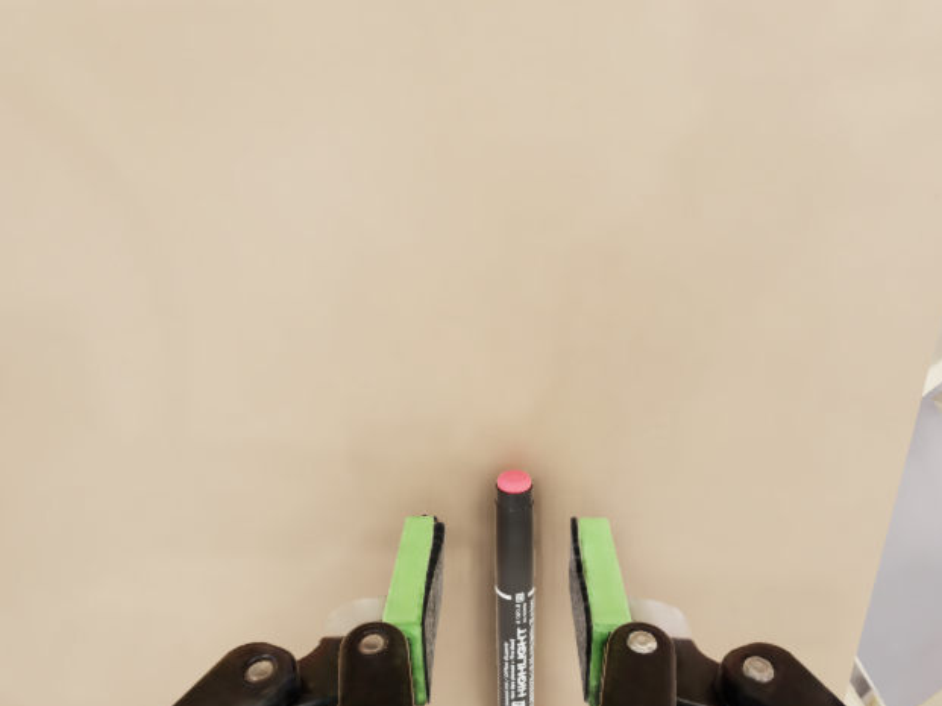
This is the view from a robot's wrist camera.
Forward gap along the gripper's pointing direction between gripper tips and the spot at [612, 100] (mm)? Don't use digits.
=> fifteen millimetres
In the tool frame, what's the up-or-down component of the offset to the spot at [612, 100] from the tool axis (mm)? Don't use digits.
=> ninety-nine millimetres up
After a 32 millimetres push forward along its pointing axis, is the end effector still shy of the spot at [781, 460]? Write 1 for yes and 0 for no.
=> 0
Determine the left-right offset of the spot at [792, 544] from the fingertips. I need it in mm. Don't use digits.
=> seventy-seven millimetres to the right
